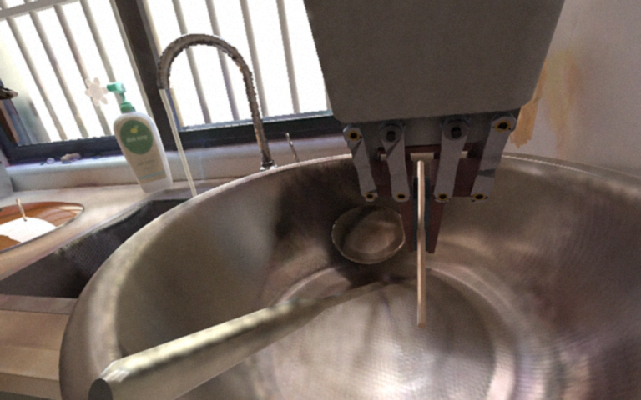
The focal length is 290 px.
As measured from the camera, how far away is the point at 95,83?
3.380 feet

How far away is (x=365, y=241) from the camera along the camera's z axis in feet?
1.21

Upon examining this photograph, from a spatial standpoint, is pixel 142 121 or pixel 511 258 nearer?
pixel 511 258

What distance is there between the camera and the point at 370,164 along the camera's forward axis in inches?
7.46

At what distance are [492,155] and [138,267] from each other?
0.744 ft

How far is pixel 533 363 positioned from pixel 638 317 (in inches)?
2.88

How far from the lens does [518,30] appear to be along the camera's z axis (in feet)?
0.31

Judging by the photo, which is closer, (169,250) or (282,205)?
(169,250)

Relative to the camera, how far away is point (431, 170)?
6.88 inches

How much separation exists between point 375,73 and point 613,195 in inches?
8.47

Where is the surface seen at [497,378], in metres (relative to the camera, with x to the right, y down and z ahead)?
(0.127, 0.128, 0.210)

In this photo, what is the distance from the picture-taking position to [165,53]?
1.649 ft

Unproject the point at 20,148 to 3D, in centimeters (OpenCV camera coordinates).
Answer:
(-108.9, -18.6, 106.4)

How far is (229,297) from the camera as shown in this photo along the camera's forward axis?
0.29m

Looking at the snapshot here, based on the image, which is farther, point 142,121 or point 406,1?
point 142,121

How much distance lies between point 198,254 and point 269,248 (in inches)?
3.61

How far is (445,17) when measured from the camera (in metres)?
0.10

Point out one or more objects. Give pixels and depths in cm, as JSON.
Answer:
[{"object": "brown glass pot lid", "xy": [30, 231], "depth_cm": 59.2}, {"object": "white dish soap bottle", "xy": [149, 150], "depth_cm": 74.2}, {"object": "metal tap", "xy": [229, 49], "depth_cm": 55.8}, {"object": "window", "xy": [27, 150], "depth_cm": 105.5}]
